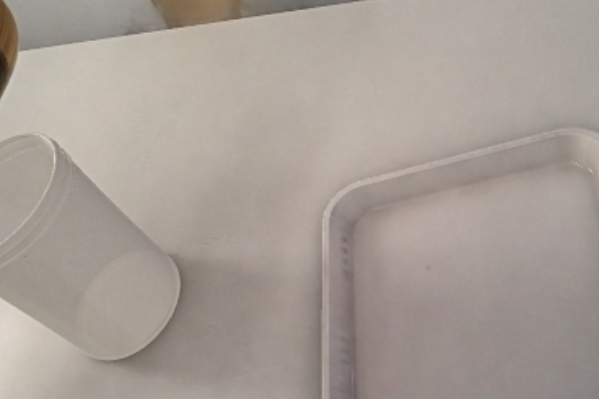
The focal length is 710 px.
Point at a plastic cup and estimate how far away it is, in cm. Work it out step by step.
Pixel: (126, 295)
Opposite edges: (9, 302), (111, 200)
Span in the image = √((111 − 9)² + (302 − 200)²) = 144 px
Physical span ≈ 8.8 cm
Depth = focal length × physical span / span in the image = 710 × 8.8 / 144 = 43.4 cm
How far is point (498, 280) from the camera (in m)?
0.403
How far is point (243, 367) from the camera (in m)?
0.451
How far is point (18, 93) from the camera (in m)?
0.780
